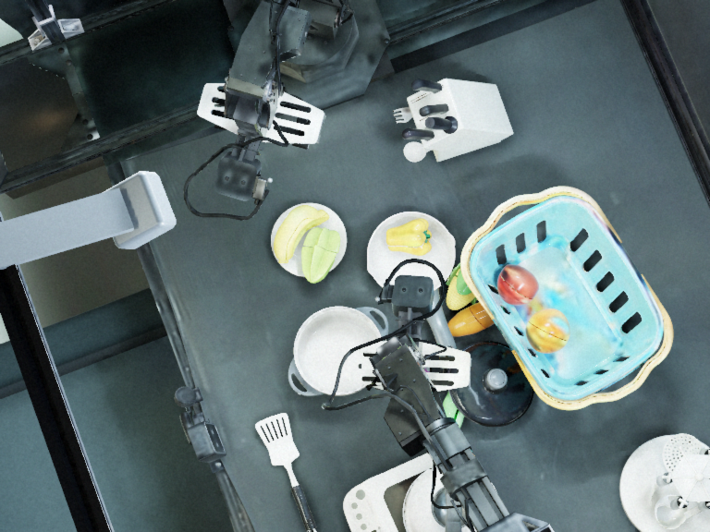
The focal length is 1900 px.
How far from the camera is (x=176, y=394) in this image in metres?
2.470

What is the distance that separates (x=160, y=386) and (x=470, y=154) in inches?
22.44

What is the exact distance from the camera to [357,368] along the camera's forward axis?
232.0 cm

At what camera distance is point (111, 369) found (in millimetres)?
2738

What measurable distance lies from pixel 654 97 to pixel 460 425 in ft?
1.705

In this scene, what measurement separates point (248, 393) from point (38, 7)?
0.574 m

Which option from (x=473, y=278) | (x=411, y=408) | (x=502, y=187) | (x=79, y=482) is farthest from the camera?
(x=502, y=187)

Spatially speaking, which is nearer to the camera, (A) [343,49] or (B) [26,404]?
(A) [343,49]

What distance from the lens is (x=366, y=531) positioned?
2.435m

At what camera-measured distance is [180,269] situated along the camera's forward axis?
2537 mm

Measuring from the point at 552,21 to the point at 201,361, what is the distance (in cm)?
66.5

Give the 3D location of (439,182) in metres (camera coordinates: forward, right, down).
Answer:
(2.550, 0.114, -0.112)

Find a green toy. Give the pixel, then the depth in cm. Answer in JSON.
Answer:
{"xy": [316, 266], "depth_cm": 248.6}

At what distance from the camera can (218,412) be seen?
2.498 meters

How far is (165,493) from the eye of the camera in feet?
8.856

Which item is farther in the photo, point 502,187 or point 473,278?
point 502,187

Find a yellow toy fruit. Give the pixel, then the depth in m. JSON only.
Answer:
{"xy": [306, 221], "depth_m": 2.504}

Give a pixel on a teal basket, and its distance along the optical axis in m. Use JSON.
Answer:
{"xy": [601, 330], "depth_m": 2.502}

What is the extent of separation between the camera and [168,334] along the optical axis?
8.271 feet

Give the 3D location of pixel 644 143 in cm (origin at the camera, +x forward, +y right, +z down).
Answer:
(255.2, 39.0, -16.5)
